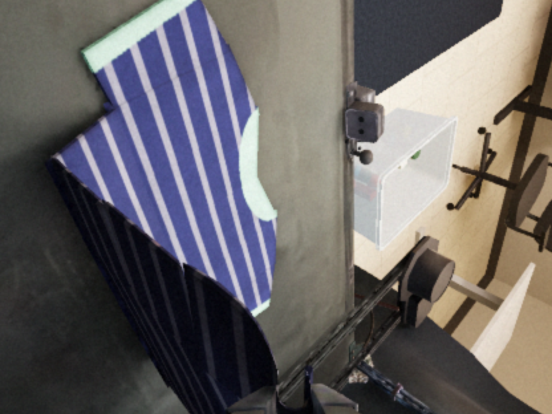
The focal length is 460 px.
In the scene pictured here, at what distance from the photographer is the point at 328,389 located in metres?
0.175

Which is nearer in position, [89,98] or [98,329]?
[89,98]

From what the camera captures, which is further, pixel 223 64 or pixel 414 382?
pixel 414 382

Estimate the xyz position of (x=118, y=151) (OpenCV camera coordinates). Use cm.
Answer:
(-13.0, -4.6, 38.8)

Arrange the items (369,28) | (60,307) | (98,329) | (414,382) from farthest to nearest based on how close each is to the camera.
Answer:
(369,28) → (414,382) → (98,329) → (60,307)

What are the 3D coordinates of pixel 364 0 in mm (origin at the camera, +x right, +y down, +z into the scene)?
(342, -799, 1747)

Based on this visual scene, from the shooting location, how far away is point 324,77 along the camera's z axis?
55.8 centimetres

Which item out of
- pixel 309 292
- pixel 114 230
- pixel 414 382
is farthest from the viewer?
pixel 414 382

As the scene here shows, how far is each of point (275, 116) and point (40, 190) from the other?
256mm

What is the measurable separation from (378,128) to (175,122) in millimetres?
288

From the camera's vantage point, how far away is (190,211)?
0.482m

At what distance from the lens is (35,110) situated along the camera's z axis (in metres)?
0.339

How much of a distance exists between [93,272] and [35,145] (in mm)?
135

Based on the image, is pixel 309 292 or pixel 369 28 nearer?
pixel 309 292

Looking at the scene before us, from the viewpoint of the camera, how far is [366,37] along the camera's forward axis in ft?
6.084

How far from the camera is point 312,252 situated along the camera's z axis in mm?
705

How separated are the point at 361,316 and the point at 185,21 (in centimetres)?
67.9

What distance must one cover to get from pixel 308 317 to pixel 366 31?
1.422 m

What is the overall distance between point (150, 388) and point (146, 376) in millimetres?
23

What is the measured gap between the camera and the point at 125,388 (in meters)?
0.527

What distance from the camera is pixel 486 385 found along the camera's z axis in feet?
3.388

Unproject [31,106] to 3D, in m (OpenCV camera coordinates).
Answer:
(-0.174, -0.072, 0.336)

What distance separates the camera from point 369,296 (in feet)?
3.021
